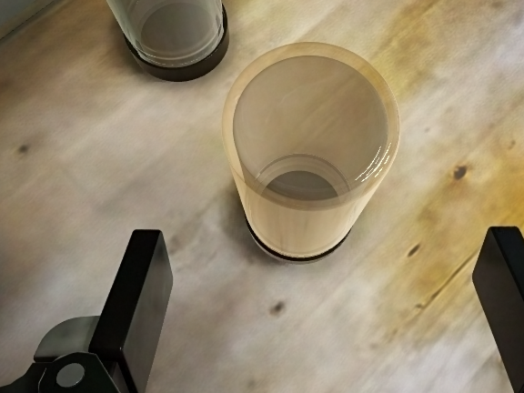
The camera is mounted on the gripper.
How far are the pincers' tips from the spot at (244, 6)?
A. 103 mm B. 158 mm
B
